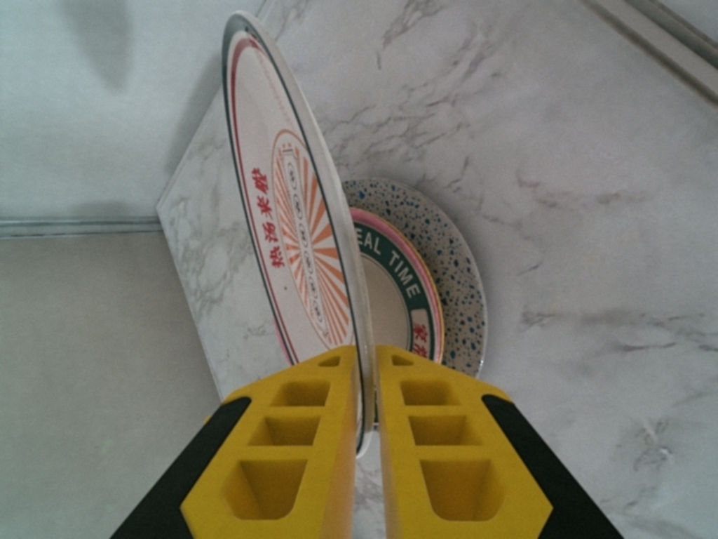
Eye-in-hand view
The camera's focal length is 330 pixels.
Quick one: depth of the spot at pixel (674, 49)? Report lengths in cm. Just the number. 11.0
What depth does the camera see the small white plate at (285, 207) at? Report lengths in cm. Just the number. 17.2
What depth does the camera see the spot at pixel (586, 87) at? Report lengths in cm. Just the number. 21.2
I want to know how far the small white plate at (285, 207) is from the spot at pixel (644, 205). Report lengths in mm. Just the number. 218
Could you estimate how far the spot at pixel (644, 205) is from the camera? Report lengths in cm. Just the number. 20.2
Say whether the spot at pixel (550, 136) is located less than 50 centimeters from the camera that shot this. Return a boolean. True
